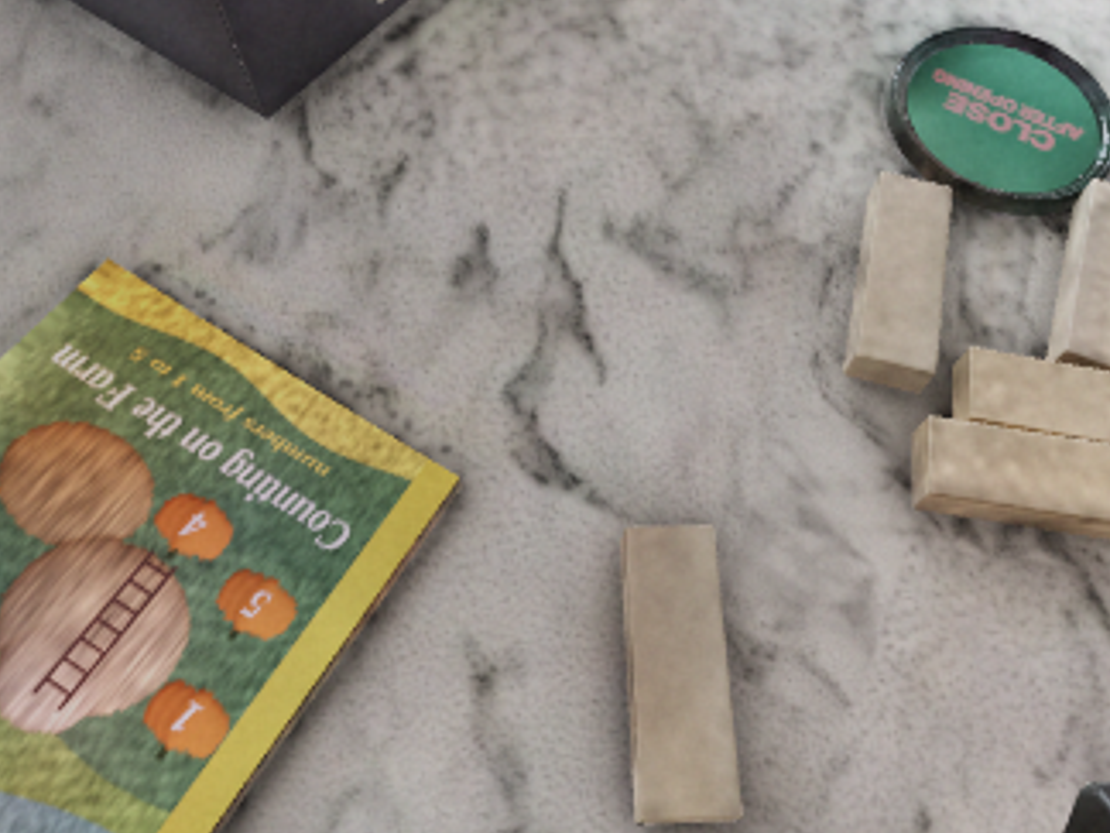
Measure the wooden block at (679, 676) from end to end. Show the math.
Real size: about 7.5 cm
Opposite edges: (670, 525), (689, 821)
Apparent size = sqrt((689 - 670)^2 + (821 - 525)^2) = 297 px
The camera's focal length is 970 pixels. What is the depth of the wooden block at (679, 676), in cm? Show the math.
Depth = focal length * real size / apparent size = 970 * 7.5 / 297 = 24.5 cm
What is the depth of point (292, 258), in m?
0.322
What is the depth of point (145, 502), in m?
0.271
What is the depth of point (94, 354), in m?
0.286
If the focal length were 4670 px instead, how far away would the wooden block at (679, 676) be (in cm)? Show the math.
Depth = focal length * real size / apparent size = 4670 * 7.5 / 297 = 117.9 cm
